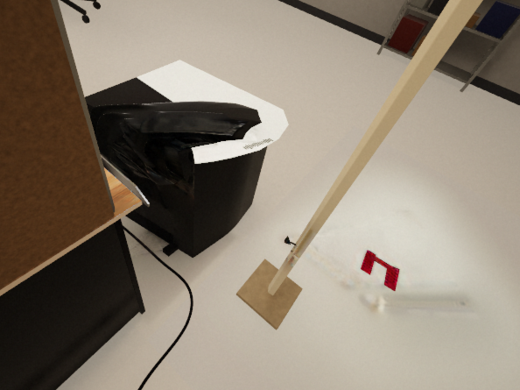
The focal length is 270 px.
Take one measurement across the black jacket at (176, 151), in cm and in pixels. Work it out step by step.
Real size ≈ 23.1 cm
Edge pixels: (175, 101), (178, 181)
Size in pixels = √((178 - 175)² + (181 - 101)²) = 80 px
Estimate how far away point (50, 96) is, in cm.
27.4
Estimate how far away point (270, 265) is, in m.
1.038
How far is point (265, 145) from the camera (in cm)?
76.3
